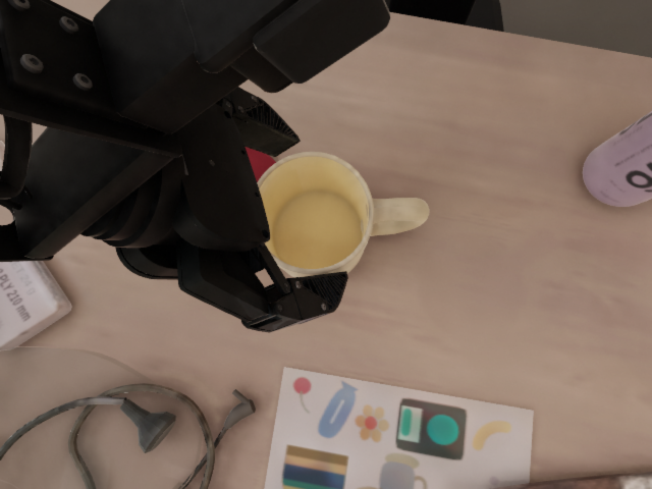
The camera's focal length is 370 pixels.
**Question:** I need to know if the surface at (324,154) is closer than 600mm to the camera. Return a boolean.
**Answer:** True

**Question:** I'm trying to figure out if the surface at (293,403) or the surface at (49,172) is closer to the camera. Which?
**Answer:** The surface at (49,172).

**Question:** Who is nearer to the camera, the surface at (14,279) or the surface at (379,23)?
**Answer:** The surface at (379,23).

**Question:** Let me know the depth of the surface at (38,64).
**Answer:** Around 86mm.

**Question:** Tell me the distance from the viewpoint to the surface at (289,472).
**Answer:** Around 311mm.

